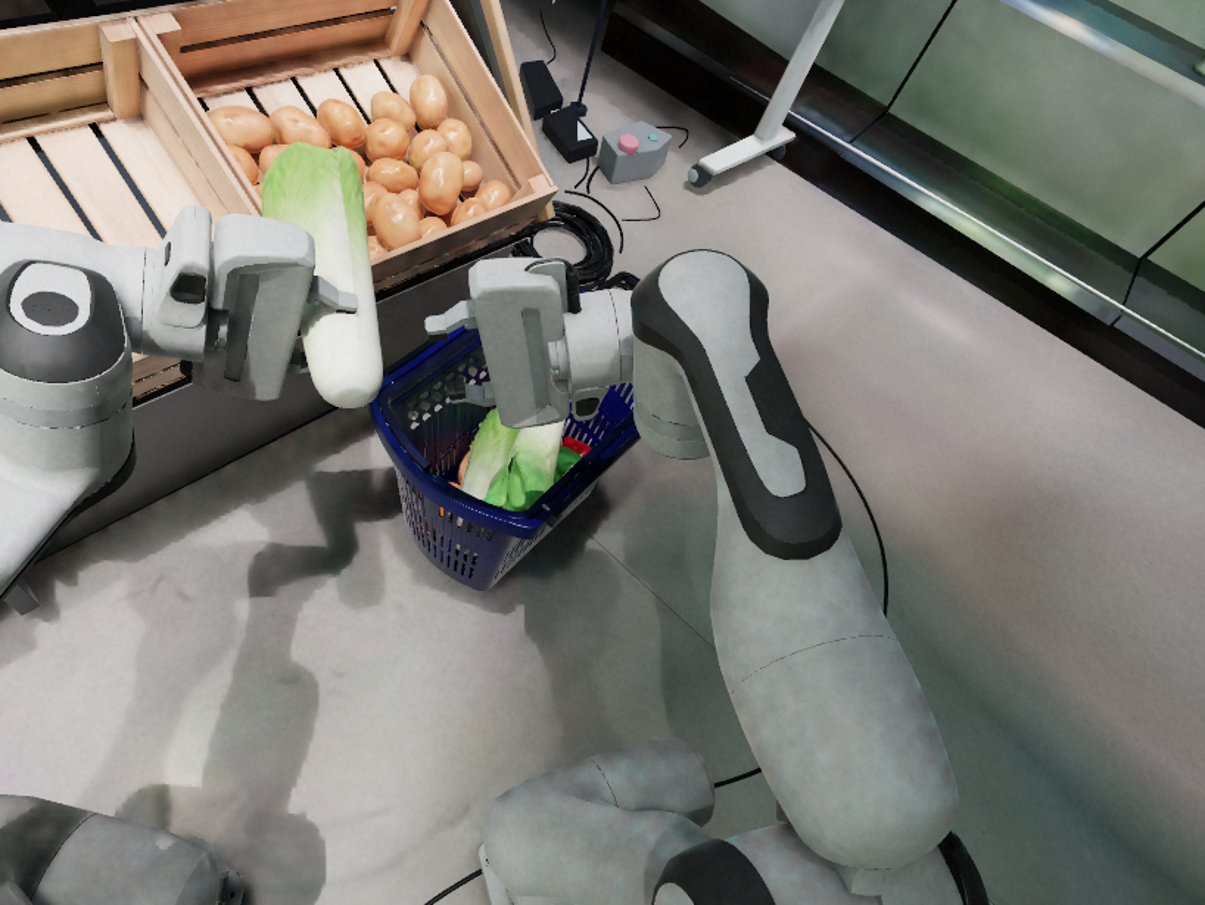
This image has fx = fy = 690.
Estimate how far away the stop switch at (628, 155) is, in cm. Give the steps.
Actual span ~ 22.7 cm
Edge pixels: (599, 166), (671, 139)
Apparent span = sqrt((671 - 599)**2 + (166 - 139)**2) = 77 px
Distance from the camera = focal length * actual span / apparent span = 690 * 22.7 / 77 = 203.4 cm
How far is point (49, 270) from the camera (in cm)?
48.3
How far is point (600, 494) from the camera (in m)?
1.378
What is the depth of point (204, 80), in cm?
94.2
